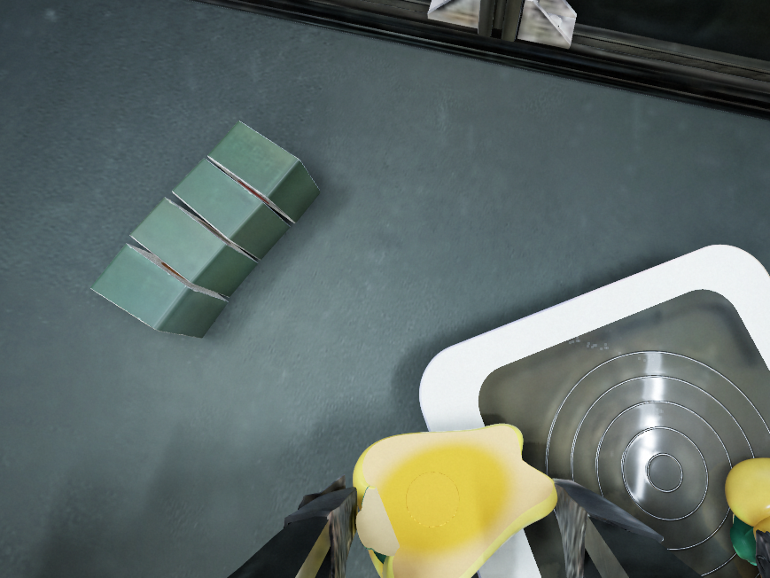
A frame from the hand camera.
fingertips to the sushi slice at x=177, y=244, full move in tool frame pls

left: 11.6 cm, then up: 7.6 cm, then forward: 5.3 cm

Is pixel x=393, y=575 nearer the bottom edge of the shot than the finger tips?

yes

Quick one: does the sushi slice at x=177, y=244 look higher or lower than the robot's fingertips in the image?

higher

